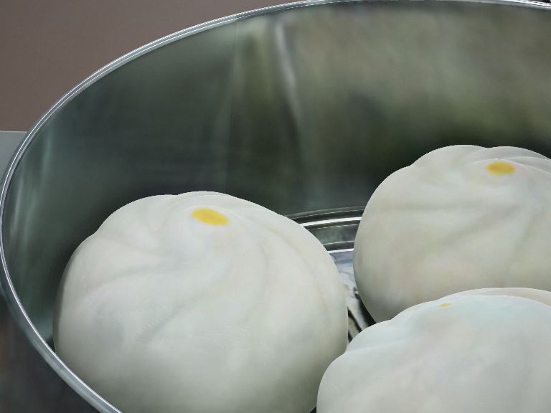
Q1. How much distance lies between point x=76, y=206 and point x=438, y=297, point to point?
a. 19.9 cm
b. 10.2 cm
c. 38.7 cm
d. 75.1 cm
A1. b

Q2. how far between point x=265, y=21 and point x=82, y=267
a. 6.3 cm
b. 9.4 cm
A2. b

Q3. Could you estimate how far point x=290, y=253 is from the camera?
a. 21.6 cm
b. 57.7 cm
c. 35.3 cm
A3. b

